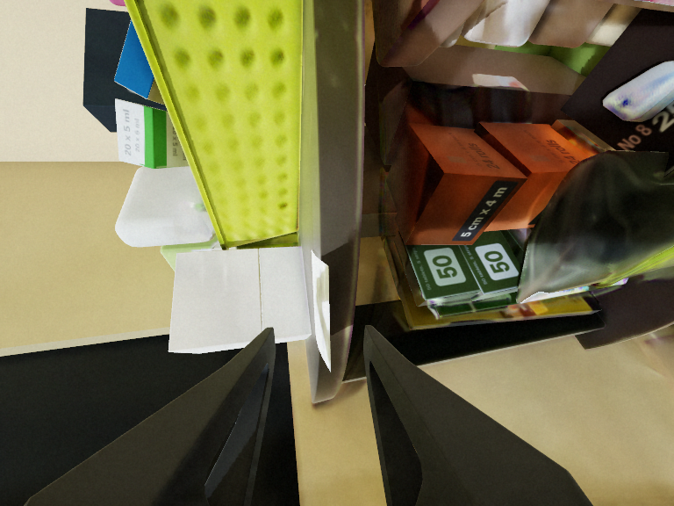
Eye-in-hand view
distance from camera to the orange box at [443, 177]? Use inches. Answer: 7.7 in
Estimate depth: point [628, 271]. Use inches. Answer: 8.5 in
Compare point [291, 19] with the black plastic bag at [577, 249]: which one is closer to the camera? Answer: point [291, 19]
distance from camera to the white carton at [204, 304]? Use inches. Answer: 7.7 in
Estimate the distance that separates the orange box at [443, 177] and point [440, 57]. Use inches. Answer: 6.4 in
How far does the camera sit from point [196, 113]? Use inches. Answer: 5.5 in
